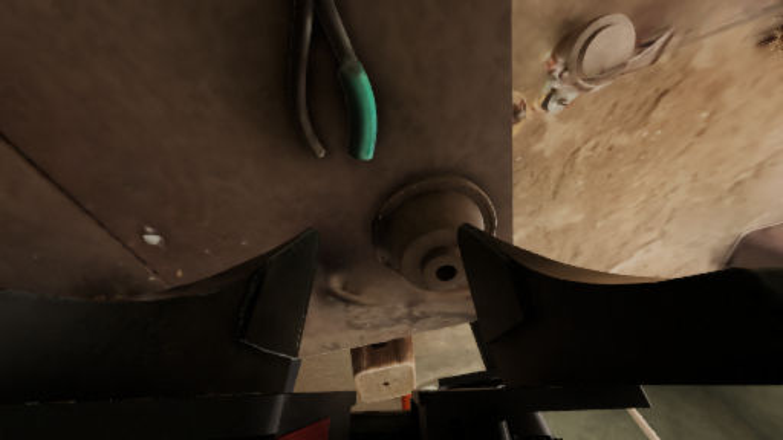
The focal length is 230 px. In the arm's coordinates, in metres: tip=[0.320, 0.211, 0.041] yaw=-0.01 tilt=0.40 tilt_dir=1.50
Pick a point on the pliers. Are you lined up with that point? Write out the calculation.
Pliers: pixel (341, 46)
Spot straight below the gripper: (384, 183)
Error right in the picture ≈ -0.021 m
Error up in the picture ≈ 0.091 m
Picture right, in the arm's axes = (cos(yaw), sin(yaw)) = (cos(-0.01), sin(-0.01)) = (1.000, -0.010)
Picture up, in the arm's axes = (-sin(yaw), cos(yaw)) = (0.010, 1.000)
Move = error right * picture right + error up * picture up = -0.021 * (1.000, -0.010) + 0.091 * (0.010, 1.000) = (-0.020, 0.091) m
New position = tip + move = (0.320, 0.211) + (-0.020, 0.091) = (0.300, 0.302) m
Length of the move = sqrt((-0.020)^2 + 0.091^2) = 0.093 m
Lined up (within 0.02 m)? 0.093 >= 0.02, so no
